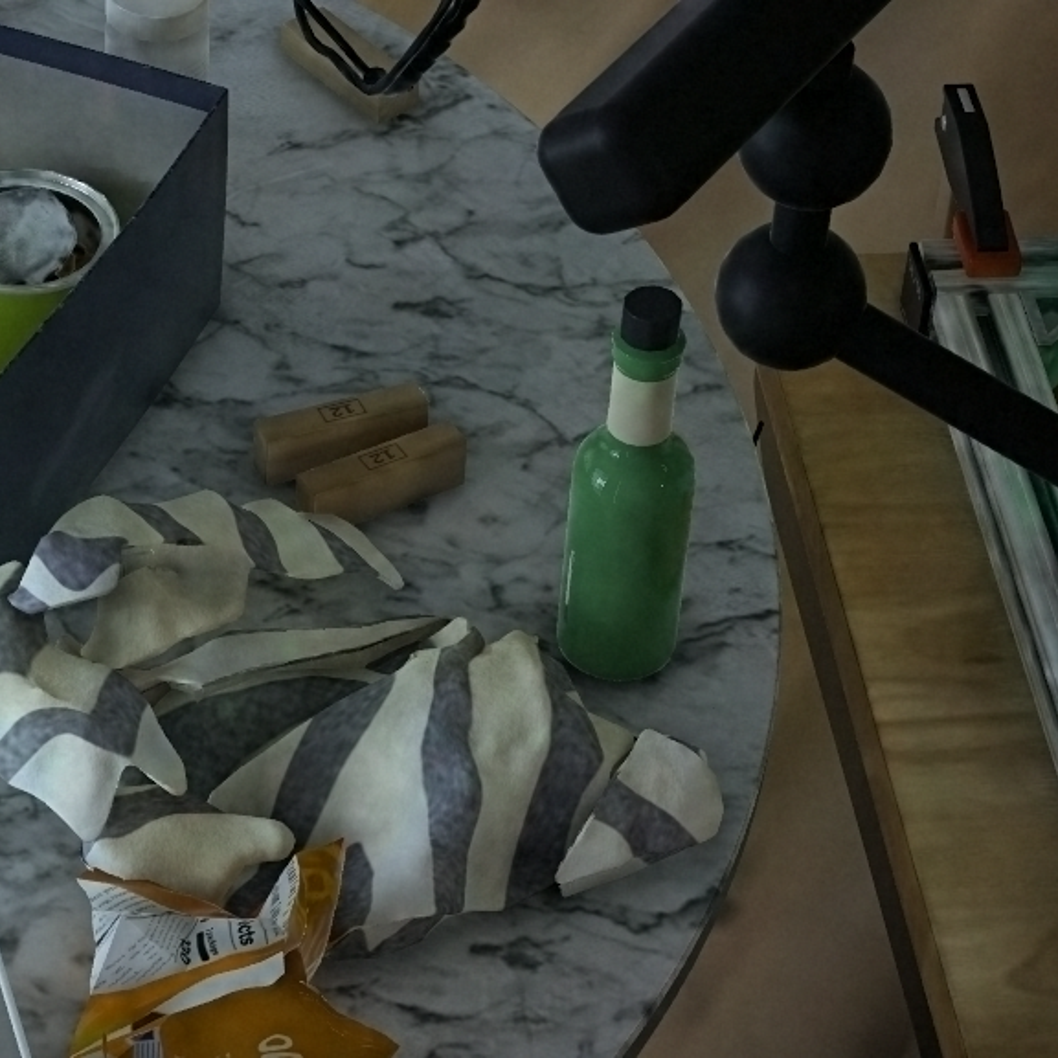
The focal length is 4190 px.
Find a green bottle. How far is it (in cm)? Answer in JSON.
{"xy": [610, 640], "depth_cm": 165.3}
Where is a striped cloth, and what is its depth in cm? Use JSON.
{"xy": [452, 733], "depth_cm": 157.5}
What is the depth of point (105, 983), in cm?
148.8
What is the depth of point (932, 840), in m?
1.647
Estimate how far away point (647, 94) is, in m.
0.928
